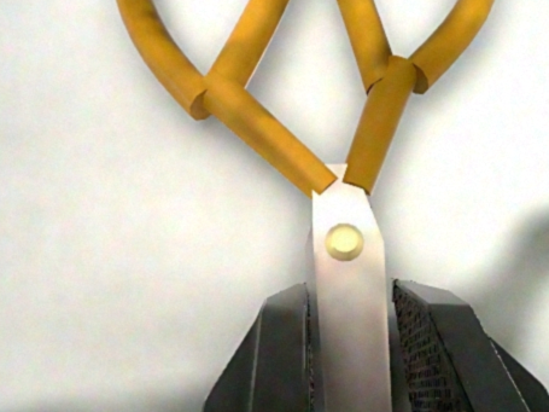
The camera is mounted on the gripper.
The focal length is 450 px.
> I'd like to know which is nearer the camera: point (150, 1) or the orange handled scissors at (339, 348).
Closer: the orange handled scissors at (339, 348)
> how far away is point (333, 312) from the camera in this shot
(Unit: cm)
Its depth is about 9.5 cm.
> Is the distance from the camera to point (373, 123) smaller than the distance from the camera to point (457, 343)? Yes or no?
No.
> depth from camera for point (263, 42)
(Unit: cm)
The camera is 12.8 cm from point (263, 42).
